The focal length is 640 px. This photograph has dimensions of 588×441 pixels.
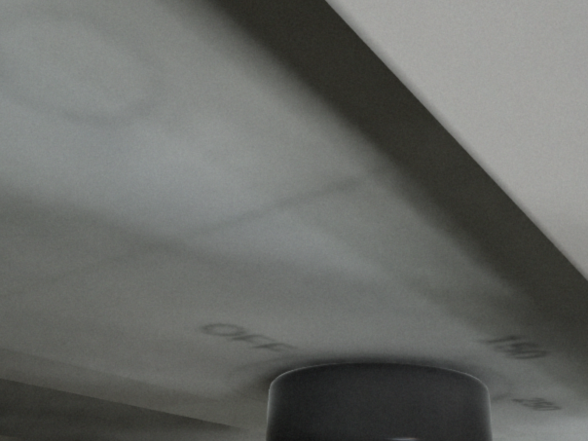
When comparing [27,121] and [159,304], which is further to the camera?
[159,304]

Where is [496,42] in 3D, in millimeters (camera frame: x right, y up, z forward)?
(7, 7, 24)

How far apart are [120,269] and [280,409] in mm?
46

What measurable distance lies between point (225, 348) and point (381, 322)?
2.7cm

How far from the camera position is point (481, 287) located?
0.068m

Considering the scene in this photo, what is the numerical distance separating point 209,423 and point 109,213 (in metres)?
0.129

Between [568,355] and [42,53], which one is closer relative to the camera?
[42,53]

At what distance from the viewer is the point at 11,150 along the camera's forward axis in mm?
48

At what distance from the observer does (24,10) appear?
0.114 feet

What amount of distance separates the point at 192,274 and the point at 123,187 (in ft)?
0.062

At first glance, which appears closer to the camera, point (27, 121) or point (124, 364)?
point (27, 121)

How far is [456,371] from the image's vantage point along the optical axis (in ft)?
0.329

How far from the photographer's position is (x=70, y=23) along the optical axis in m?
0.035

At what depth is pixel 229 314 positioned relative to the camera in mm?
81

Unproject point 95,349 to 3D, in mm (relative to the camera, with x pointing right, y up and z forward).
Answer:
(-31, -20, 101)

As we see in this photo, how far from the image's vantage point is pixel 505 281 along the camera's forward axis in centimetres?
6.7

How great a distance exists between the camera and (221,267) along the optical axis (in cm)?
6.7
